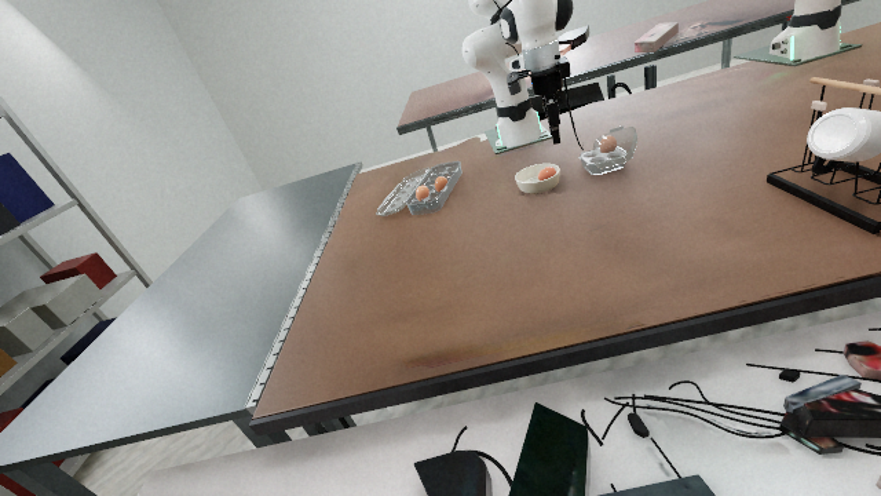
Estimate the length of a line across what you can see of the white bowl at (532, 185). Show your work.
Actual size ~ 11.0 cm
Edge pixels: (516, 182), (558, 175)
Apparent size = sqrt((558 - 516)**2 + (182 - 175)**2) = 43 px
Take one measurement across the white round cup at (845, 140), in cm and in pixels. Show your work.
Actual size ~ 9.0 cm
Edge pixels: (835, 110), (853, 162)
Apparent size = sqrt((853 - 835)**2 + (162 - 110)**2) = 55 px
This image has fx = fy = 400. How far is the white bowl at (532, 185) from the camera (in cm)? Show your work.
Distance = focal length * actual size / apparent size = 400 * 11.0 / 43 = 102.3 cm
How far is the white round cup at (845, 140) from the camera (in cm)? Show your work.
Distance = focal length * actual size / apparent size = 400 * 9.0 / 55 = 65.5 cm
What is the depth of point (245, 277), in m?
1.134
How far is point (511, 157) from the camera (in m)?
1.329
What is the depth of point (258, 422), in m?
0.652
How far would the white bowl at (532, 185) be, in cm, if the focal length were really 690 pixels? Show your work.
Distance = focal length * actual size / apparent size = 690 * 11.0 / 43 = 176.5 cm
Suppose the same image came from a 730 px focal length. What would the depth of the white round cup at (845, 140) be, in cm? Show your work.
Distance = focal length * actual size / apparent size = 730 * 9.0 / 55 = 119.5 cm
